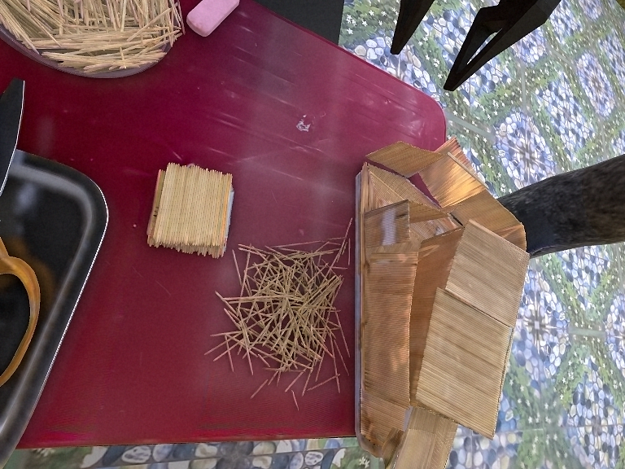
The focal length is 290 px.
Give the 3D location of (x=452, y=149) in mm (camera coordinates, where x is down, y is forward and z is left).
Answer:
(-97, 335, -160)

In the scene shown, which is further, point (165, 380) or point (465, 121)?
point (465, 121)

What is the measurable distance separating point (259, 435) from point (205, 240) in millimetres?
179

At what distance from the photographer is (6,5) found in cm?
22.8

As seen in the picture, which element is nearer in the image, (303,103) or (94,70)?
(94,70)

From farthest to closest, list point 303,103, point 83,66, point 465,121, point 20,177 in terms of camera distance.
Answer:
point 465,121, point 303,103, point 83,66, point 20,177

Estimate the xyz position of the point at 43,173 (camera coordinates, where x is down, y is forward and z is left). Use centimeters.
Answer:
(-4.4, 21.2, 19.5)

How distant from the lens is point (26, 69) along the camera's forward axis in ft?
0.761

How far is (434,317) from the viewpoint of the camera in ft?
0.858

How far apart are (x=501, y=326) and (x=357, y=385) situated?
149 mm

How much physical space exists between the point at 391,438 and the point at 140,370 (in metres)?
0.226

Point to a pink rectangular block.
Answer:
[218,9]

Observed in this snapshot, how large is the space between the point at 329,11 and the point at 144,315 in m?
0.814

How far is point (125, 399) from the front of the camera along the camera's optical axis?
224 millimetres

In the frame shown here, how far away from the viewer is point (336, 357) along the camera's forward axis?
304mm

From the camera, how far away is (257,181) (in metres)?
0.298

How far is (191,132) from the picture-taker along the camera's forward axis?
10.97 inches

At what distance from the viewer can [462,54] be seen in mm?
267

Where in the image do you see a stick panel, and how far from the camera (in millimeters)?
(209, 203), 263 millimeters

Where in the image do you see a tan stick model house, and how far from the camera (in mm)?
(413, 247), 360 mm
